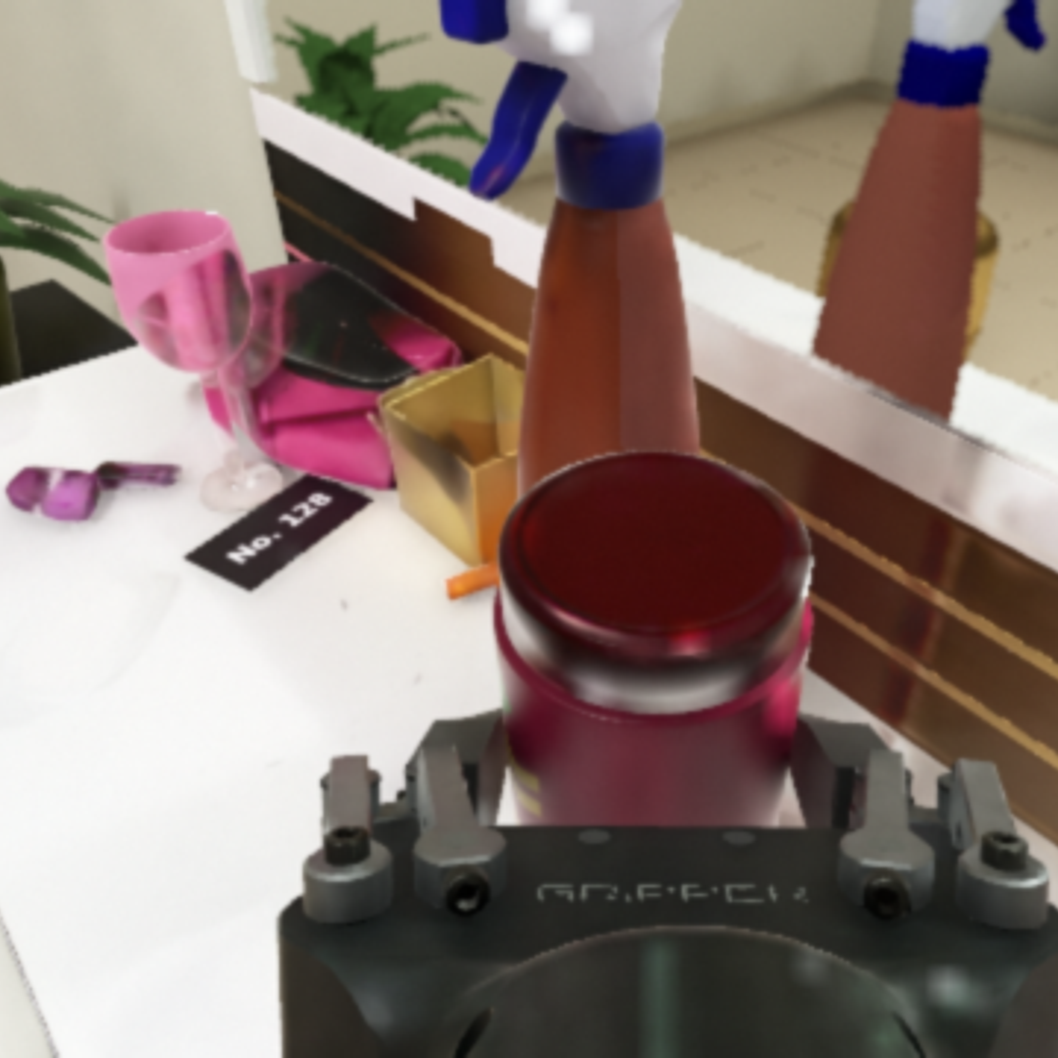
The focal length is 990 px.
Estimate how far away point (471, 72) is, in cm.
44.5
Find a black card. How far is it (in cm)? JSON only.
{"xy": [265, 542], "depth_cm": 49.4}
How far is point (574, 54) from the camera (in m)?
0.237
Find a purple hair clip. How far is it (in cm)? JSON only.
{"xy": [77, 486], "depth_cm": 51.2}
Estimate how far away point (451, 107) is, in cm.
46.9
